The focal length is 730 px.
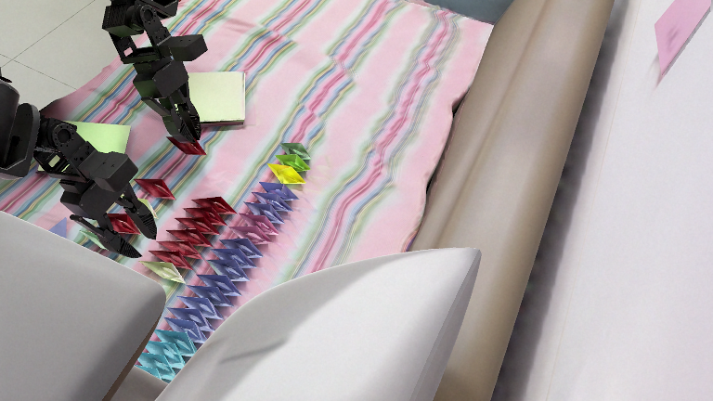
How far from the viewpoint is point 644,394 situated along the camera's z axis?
541mm

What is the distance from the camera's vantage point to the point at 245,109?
1.51m

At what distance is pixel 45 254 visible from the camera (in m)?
0.64

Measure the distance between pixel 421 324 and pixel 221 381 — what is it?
0.588 feet

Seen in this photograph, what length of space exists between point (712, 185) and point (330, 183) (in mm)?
903

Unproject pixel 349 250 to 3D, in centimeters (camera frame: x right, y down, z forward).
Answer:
(-1.3, 9.1, 133.0)

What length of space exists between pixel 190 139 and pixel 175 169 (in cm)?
7.1

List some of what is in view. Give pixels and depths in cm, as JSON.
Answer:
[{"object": "red paper boat", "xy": [209, 229], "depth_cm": 128.4}, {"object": "pale green paper boat", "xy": [165, 272], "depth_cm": 121.5}, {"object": "periwinkle paper boat", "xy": [218, 299], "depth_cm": 119.0}]

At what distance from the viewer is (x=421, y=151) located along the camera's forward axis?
5.119 ft

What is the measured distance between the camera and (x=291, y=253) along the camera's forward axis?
1.29 metres

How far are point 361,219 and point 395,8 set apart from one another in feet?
2.47

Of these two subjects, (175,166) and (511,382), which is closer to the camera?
(511,382)

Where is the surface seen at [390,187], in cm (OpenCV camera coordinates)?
(6.8, -2.5, 145.7)

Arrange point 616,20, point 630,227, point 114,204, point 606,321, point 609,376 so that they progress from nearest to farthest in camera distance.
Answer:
point 609,376, point 606,321, point 630,227, point 114,204, point 616,20

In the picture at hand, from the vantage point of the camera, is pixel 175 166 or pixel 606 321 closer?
pixel 606 321

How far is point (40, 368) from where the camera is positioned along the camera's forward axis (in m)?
0.58

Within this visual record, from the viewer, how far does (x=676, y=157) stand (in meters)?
0.74

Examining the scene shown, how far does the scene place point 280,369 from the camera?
1.912 feet
